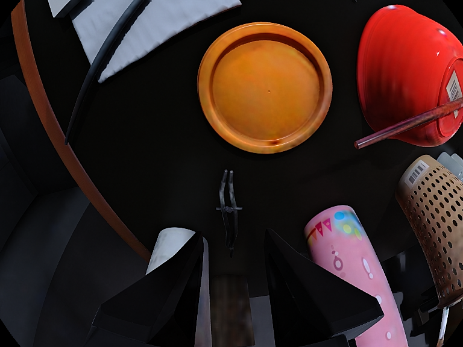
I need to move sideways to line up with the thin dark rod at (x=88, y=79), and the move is 9 centimetres left.
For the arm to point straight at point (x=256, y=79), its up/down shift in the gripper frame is 9 centimetres up.
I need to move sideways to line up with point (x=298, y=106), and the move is 4 centimetres right.
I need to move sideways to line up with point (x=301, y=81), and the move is 4 centimetres right.
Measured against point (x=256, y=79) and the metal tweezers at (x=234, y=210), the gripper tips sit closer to the metal tweezers at (x=234, y=210).
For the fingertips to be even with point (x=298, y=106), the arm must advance 3 centimetres.
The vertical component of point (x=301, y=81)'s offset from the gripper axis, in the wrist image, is 9 centimetres up.
